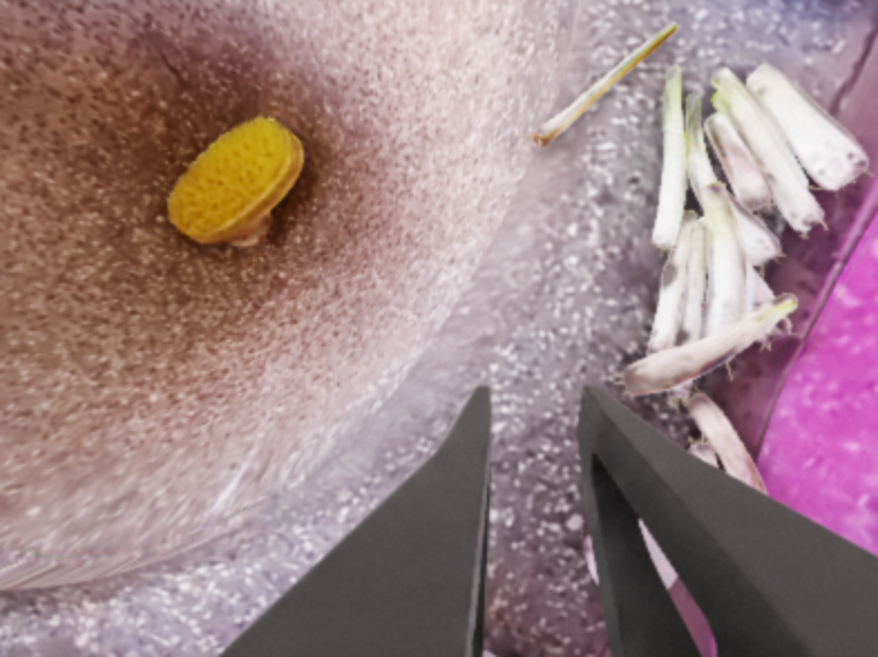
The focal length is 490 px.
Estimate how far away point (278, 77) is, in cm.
41.6
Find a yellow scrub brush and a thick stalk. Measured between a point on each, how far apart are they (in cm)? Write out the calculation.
Yellow scrub brush: at (246, 150), depth ≈ 39.9 cm
Thick stalk: at (812, 146), depth ≈ 18.5 cm
Gap in the image plane ≈ 32.9 cm
Depth gap = 39.9 - 18.5 = 21.4 cm
Straight-line distance = √(gap in the image plane² + depth gap²) = √(32.9² + 21.4²) = 39.2 cm
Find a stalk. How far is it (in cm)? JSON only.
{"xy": [552, 126], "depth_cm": 19.0}
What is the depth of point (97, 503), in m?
0.239
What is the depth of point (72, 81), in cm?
38.2
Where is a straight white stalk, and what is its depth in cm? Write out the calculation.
Location: (671, 226)
Edges: (665, 250), (681, 72)
Apparent size = √((681 - 665)² + (250 - 72)²) = 179 px
True size ≈ 7.4 cm
Distance from the camera = focal length × true size / apparent size = 490 × 7.4 / 179 = 20.3 cm
